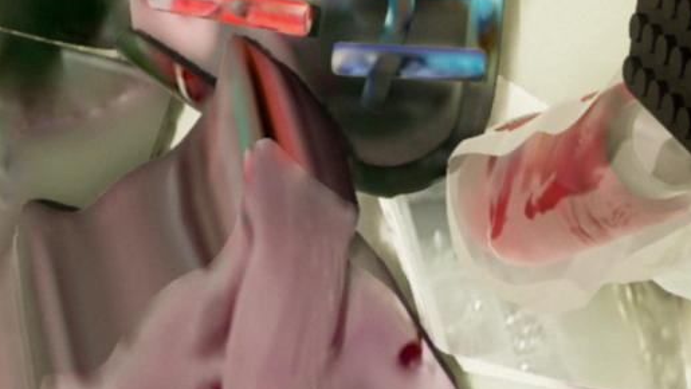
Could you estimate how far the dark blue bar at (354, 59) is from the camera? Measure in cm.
37.0 cm.
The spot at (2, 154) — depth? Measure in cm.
39.7 cm.
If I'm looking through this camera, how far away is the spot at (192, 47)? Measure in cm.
40.5 cm.
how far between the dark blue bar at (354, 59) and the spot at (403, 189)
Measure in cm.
4.8 cm.
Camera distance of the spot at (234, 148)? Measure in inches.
14.1 in.
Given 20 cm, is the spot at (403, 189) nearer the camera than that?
No.
